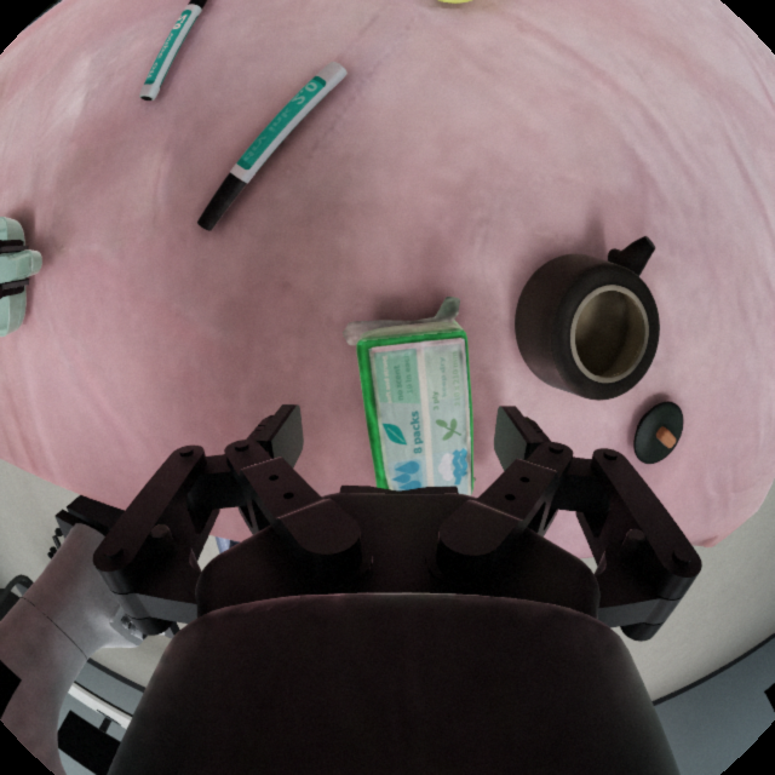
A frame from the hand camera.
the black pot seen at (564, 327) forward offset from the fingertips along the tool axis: 4.3 centimetres
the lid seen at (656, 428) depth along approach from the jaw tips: 7.8 centimetres
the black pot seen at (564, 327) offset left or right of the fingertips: 9.5 centimetres right
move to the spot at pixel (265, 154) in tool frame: 9.1 centimetres left / 15.2 centimetres up / 9.0 centimetres forward
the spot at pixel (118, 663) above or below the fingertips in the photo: below
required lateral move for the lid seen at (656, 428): right
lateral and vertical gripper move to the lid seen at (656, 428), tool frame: 22.2 centimetres right / 4.5 centimetres down
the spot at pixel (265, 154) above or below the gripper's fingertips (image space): above
